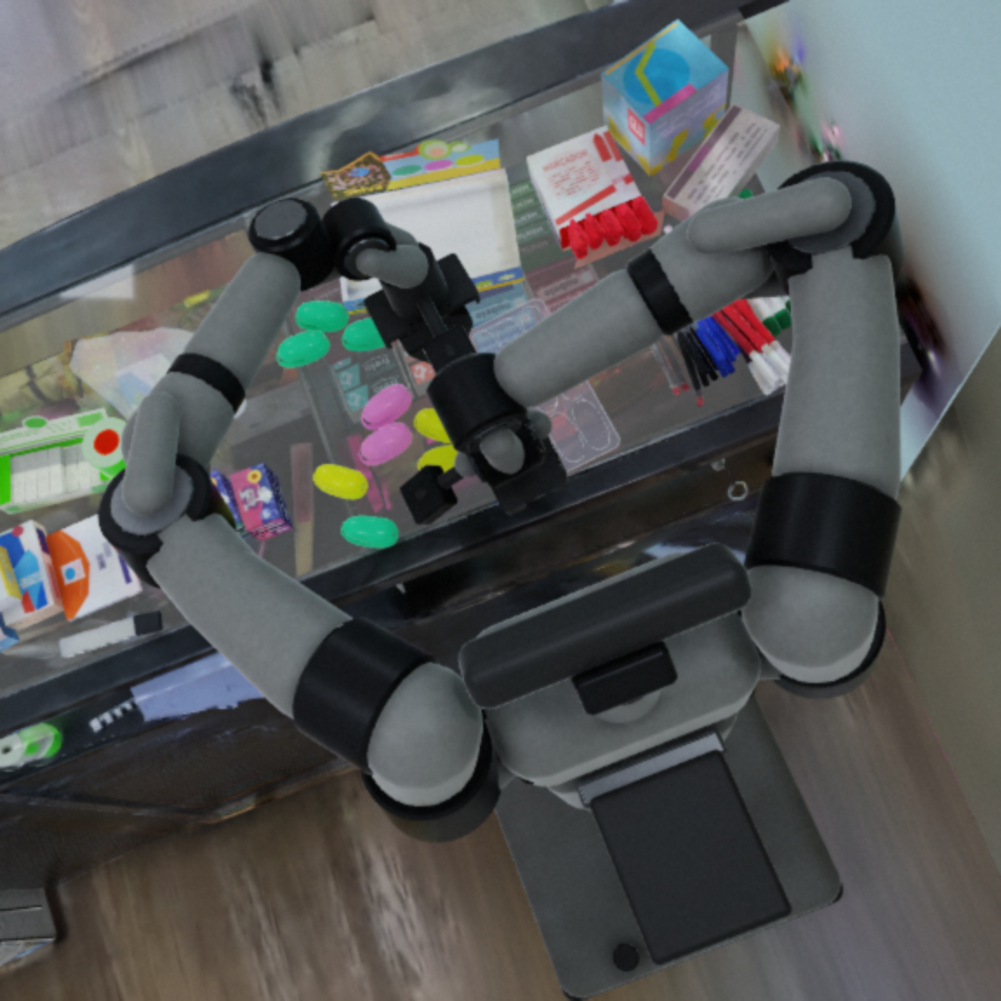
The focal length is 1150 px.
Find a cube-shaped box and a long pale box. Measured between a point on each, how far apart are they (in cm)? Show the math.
Cube-shaped box: at (656, 77), depth ~ 118.3 cm
Long pale box: at (735, 127), depth ~ 122.2 cm
Difference in the image plane ~ 10.0 cm
Depth difference = 122.2 - 118.3 = 3.9 cm
Total distance = sqrt(difference in the image plane**2 + depth difference**2) = sqrt(10.0**2 + 3.9**2) = 10.7 cm
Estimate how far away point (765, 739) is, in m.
1.86
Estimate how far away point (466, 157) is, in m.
1.23
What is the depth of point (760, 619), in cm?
71.2
